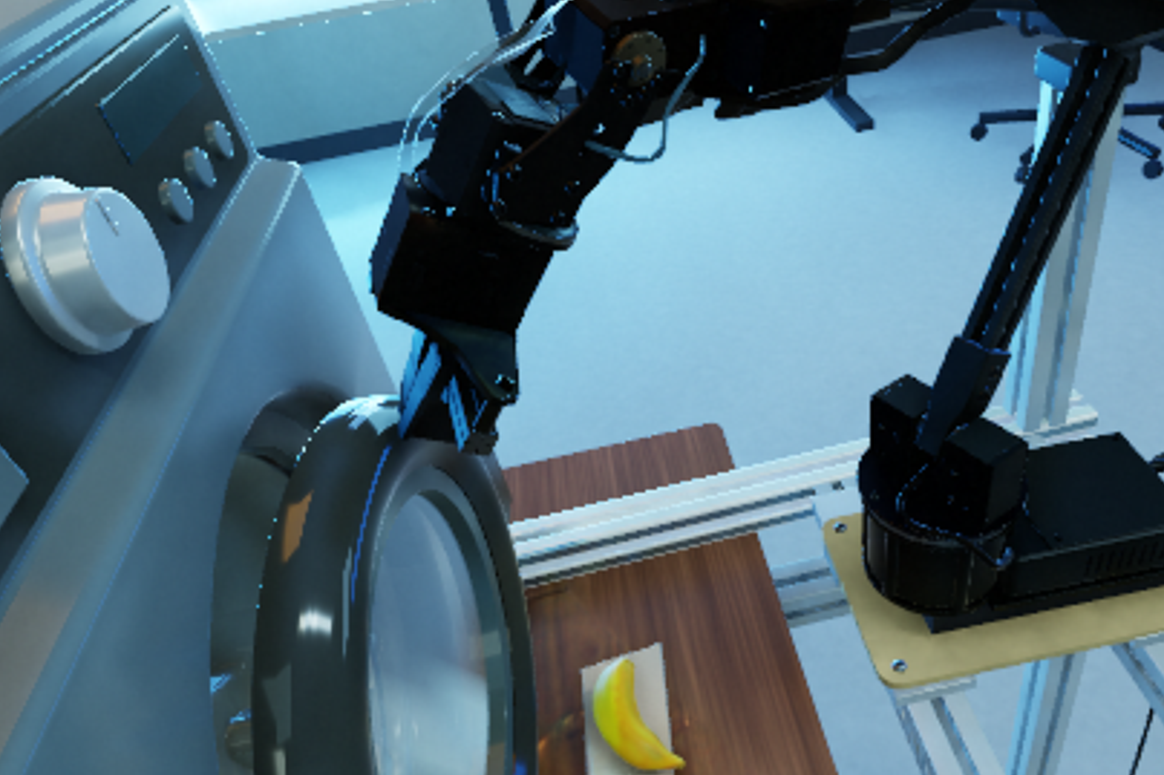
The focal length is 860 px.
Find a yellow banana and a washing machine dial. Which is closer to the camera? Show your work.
Yellow banana: pixel (615, 684), depth ≈ 57.5 cm
Washing machine dial: pixel (53, 234), depth ≈ 22.5 cm
Comparison: 22.5 < 57.5
Closer to the camera: washing machine dial
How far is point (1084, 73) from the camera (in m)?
0.42
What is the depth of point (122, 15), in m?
0.32
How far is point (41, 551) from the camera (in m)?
0.21
